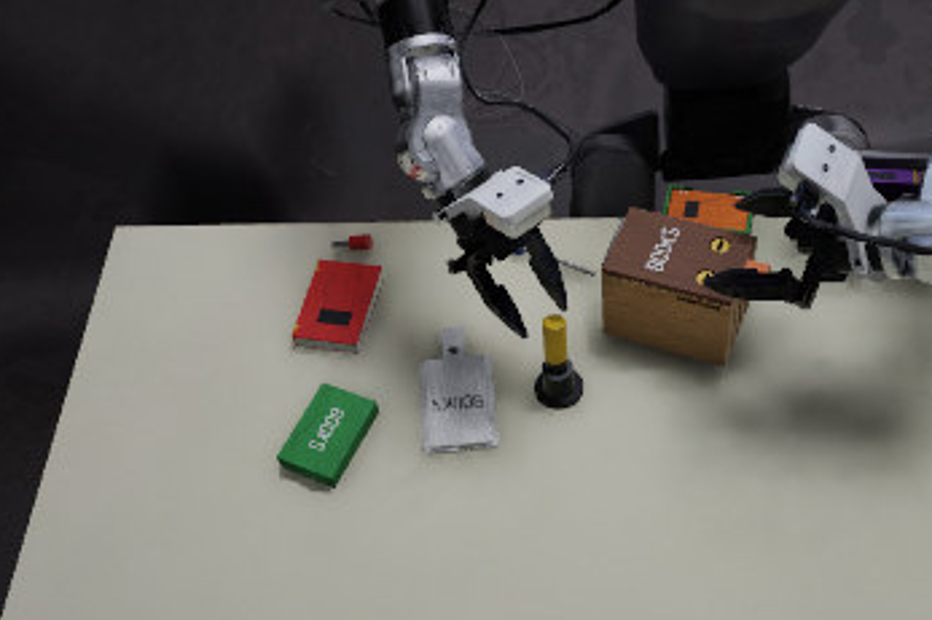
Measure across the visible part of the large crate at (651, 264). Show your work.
Actual size ≈ 11.8 cm
Edge pixels: (663, 348), (698, 222)
Size in the image = sqrt((698 - 663)^2 + (348 - 222)^2) = 131 px
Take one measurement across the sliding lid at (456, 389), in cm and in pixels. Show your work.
Actual size ≈ 6.6 cm
Edge pixels: (421, 392), (494, 386)
Size in the image = sqrt((494 - 421)^2 + (392 - 386)^2) = 73 px
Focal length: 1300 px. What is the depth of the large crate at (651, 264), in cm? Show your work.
Depth = focal length * actual size / size in the image = 1300 * 11.8 / 131 = 117.1 cm
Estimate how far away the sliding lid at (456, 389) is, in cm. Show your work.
Depth = focal length * actual size / size in the image = 1300 * 6.6 / 73 = 117.5 cm
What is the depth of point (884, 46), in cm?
241.2
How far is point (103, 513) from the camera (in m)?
1.191
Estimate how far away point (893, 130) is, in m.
2.293
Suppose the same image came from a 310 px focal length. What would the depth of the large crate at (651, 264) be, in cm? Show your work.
Depth = focal length * actual size / size in the image = 310 * 11.8 / 131 = 27.9 cm
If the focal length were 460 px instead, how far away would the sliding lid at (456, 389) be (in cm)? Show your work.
Depth = focal length * actual size / size in the image = 460 * 6.6 / 73 = 41.6 cm
